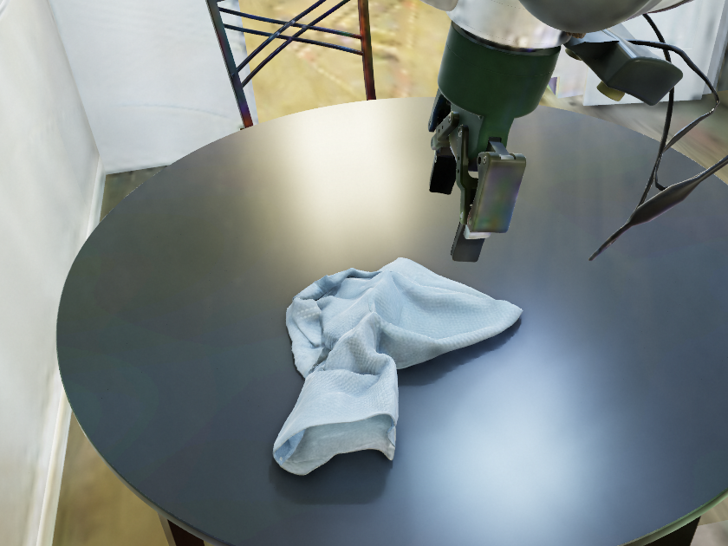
The distance from the camera to the dark chair @ (x=364, y=33) is 205.0 cm.
The camera is separated from the light blue cloth @ (x=405, y=315) by 96.7 cm.
The nearer to the camera, of point (x=602, y=52) and point (x=350, y=276), is point (x=602, y=52).
The distance of the light blue cloth @ (x=405, y=315) from the dark chair @ (x=364, y=33) is about 130.4 cm.
In the comparison between point (x=101, y=441) and point (x=252, y=314), the closer to the camera is point (x=101, y=441).
